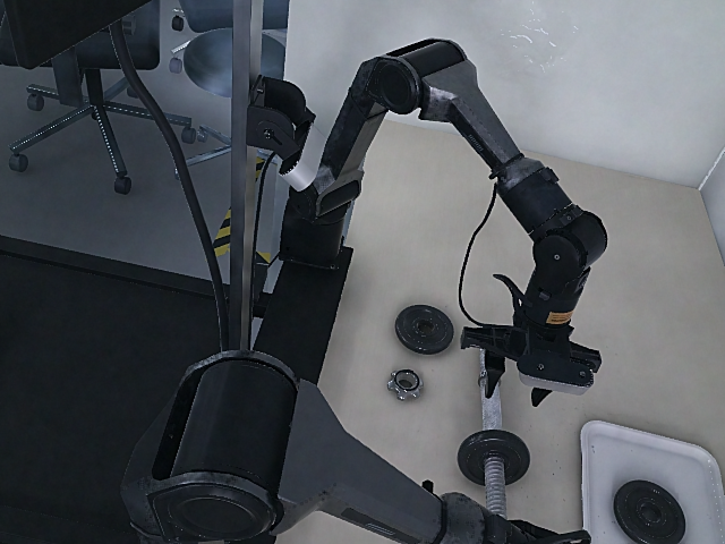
From the look of it, pixel (14,245) is 42.1 inches from the camera.
The Euclidean distance from the office chair at (93,56) to the silver star nut at (395,384) measures 65.8 inches.
The estimated distance from pixel (565,176) to the black plate at (658,496) is 28.1 inches.
Of pixel (48,262) and the office chair at (93,56), the more remote from the camera is the office chair at (93,56).
The nearer to the camera, of the silver dumbbell bar at (494,504) and the silver star nut at (395,384), is the silver dumbbell bar.
Of pixel (292,260) and the black plate at (658,496), the camera is farther from pixel (292,260).
Measured from the camera, pixel (304,138) is 23.8 inches away.
Out of pixel (300,258) and pixel (338,58), closest to the camera is pixel (300,258).
